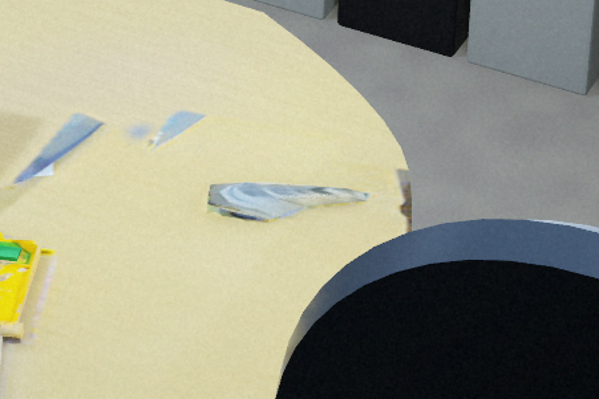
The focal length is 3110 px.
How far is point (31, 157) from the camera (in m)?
3.326
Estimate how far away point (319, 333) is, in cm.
197.5
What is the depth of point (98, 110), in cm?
339.9
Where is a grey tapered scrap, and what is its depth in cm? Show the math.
Pixel: (246, 203)
Endpoints: (207, 200), (367, 200)
Apparent span = 367 - 207 = 160 px
True span ~ 17.1 cm
Distance from the camera = focal length * true span / apparent span = 3110 * 17.1 / 160 = 332.4 cm
